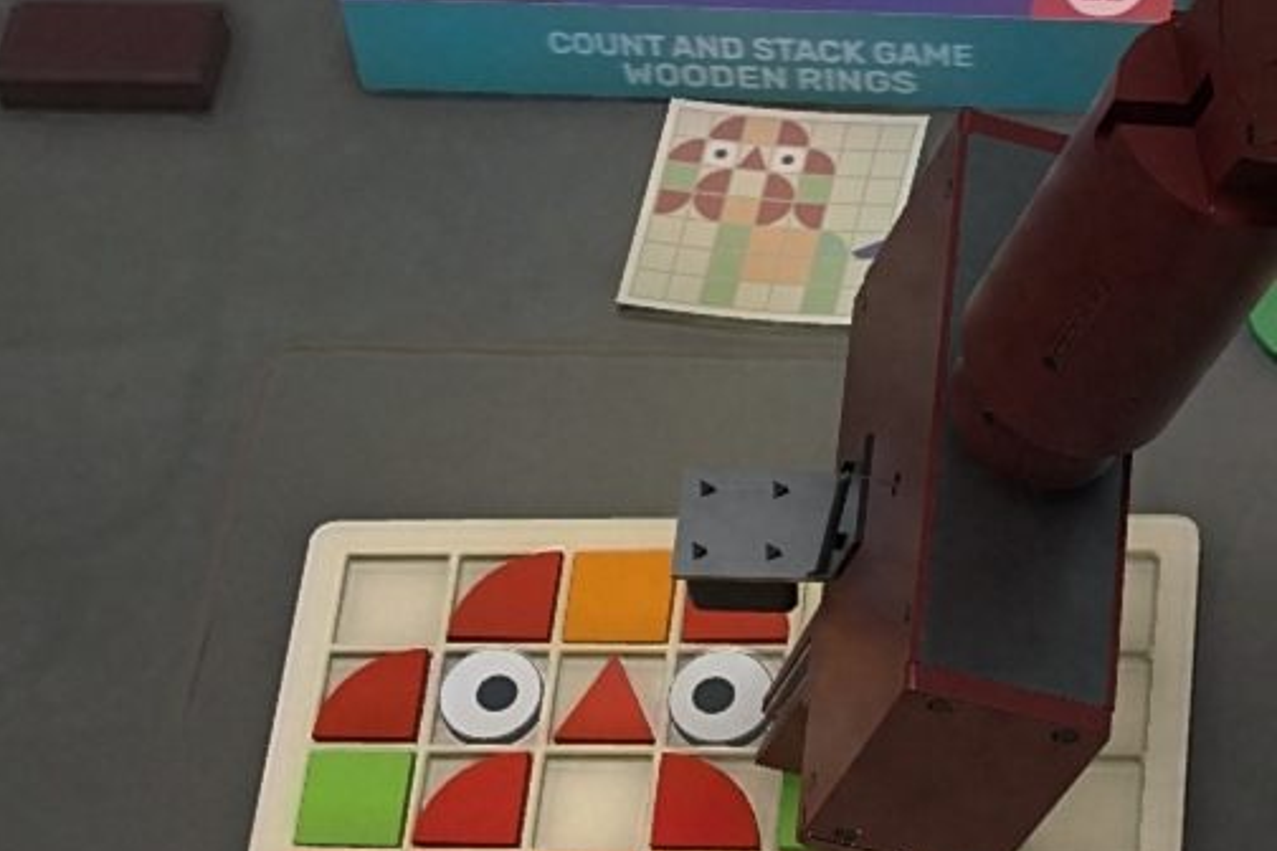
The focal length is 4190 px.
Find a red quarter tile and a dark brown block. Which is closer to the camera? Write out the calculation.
Red quarter tile: at (371, 700), depth: about 102.4 cm
Dark brown block: at (138, 56), depth: about 113.7 cm
Depths: 102.4 < 113.7
Closer: red quarter tile
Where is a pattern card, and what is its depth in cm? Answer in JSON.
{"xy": [814, 229], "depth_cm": 107.6}
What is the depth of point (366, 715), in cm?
102.2
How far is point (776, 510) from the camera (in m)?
0.901
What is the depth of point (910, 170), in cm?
107.7
